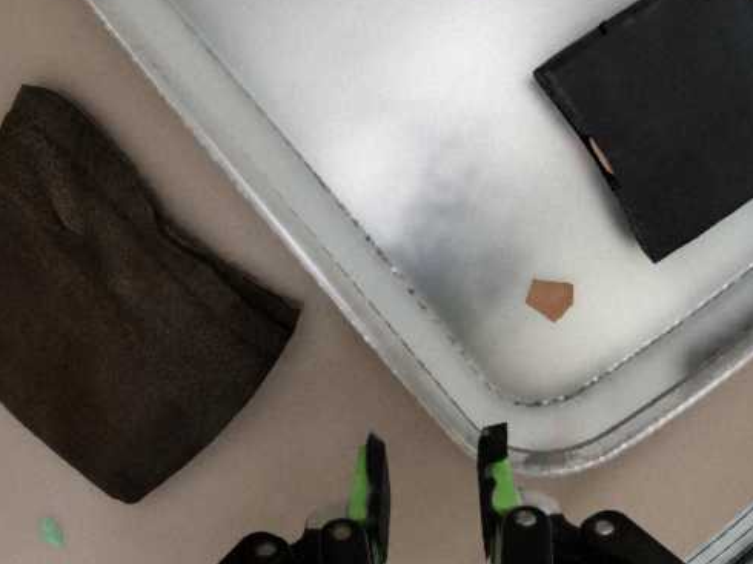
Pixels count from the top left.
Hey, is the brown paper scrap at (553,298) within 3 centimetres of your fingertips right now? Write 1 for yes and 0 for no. 0
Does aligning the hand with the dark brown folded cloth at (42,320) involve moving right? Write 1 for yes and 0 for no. 0
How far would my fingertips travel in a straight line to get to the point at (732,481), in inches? I estimate 7.5 inches.
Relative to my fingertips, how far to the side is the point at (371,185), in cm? Close to 2.2 centimetres left.
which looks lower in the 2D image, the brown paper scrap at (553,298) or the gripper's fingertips In the 2D image, the gripper's fingertips appear lower than the brown paper scrap at (553,298).
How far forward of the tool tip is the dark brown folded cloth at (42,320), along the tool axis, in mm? It's 44 millimetres.
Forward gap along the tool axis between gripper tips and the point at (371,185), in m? That'd be 0.049 metres.
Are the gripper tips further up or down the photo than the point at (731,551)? The gripper tips are further up in the photo.
